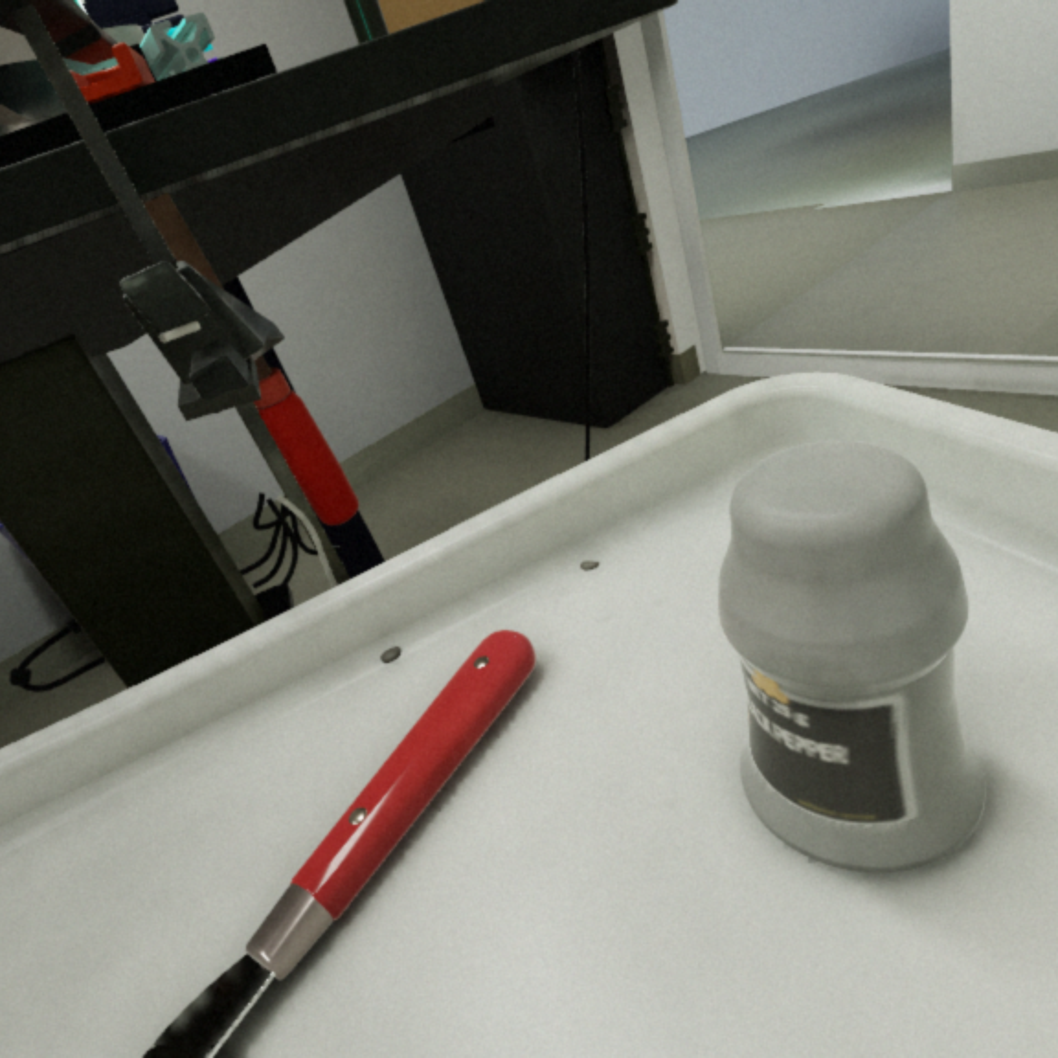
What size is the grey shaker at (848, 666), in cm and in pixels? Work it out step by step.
True size ≈ 7.7 cm
Edges: (827, 441), (869, 872)
Apparent size = √((869 - 827)² + (872 - 441)²) = 433 px
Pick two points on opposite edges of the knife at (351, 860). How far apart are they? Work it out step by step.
True size ≈ 1.4 cm
Edges: (323, 837), (370, 876)
Apparent size = √((370 - 323)² + (876 - 837)²) = 61 px
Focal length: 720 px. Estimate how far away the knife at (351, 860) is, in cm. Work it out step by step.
Distance = focal length × true size / apparent size = 720 × 1.4 / 61 = 16.5 cm
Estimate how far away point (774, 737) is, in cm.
13.0
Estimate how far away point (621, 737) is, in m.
0.174
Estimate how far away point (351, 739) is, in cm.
20.4
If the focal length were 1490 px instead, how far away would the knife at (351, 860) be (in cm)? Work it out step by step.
Distance = focal length × true size / apparent size = 1490 × 1.4 / 61 = 34.2 cm
